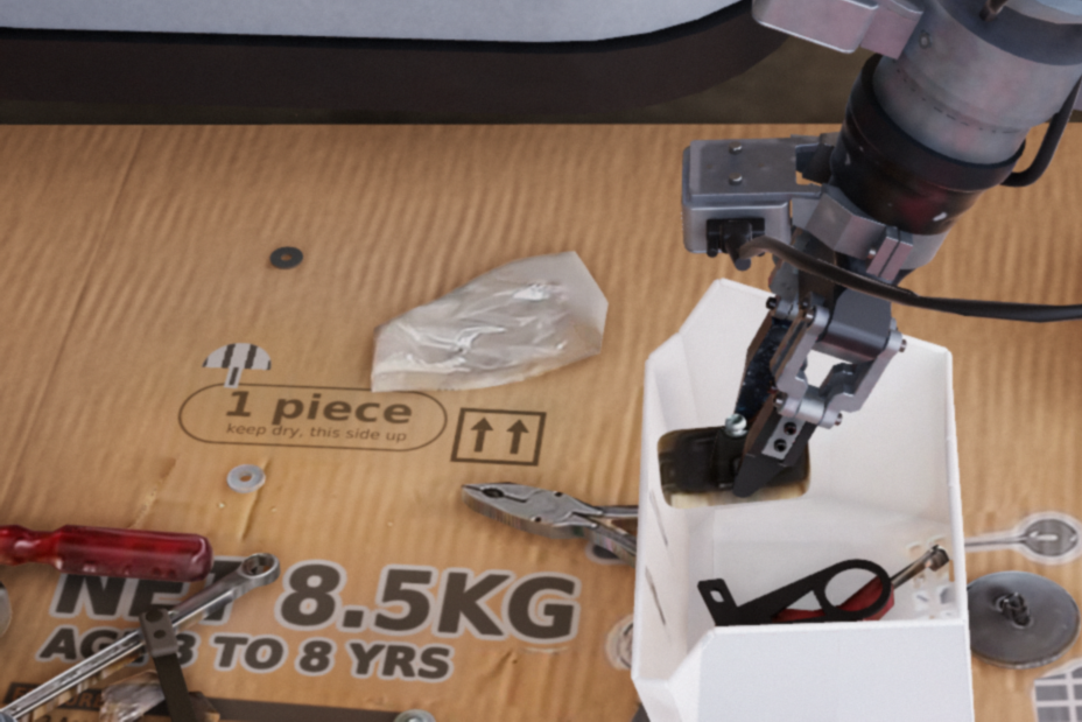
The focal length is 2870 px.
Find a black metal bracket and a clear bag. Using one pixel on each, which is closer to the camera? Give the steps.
Black metal bracket: at (781, 597), depth ≈ 129.5 cm
Clear bag: at (548, 295), depth ≈ 150.3 cm
Compare the depths: 129.5 < 150.3
Answer: black metal bracket
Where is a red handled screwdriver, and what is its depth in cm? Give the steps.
Position in the image: (22, 544)
Opposite edges: (104, 575), (108, 527)
Apparent size = sqrt((108 - 104)^2 + (575 - 527)^2) = 48 px
Real size ≈ 2.3 cm
Depth = focal length * real size / apparent size = 2870 * 2.3 / 48 = 137.5 cm
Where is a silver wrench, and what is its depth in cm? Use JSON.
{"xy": [130, 646], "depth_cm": 132.2}
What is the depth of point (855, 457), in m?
1.326
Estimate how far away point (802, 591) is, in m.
1.296
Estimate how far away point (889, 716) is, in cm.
120.5
